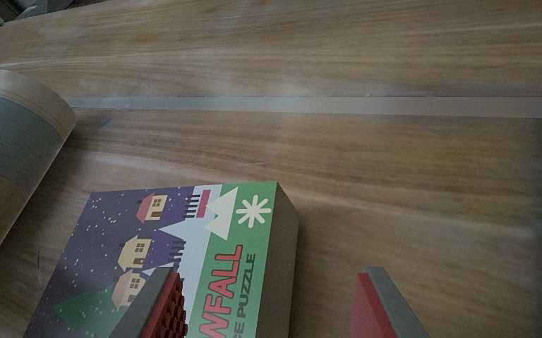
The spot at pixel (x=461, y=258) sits 137mm from the gripper's fingertips.
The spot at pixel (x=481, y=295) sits 135mm from the gripper's fingertips.
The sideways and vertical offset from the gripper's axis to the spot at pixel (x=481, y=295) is 110mm to the right and 50mm down.
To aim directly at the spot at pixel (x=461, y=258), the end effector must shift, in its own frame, down.
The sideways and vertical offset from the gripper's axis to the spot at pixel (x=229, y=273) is 21mm to the left and 38mm down.
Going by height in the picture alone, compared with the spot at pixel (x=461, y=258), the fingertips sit lower.
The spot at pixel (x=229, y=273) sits 75mm from the gripper's fingertips.
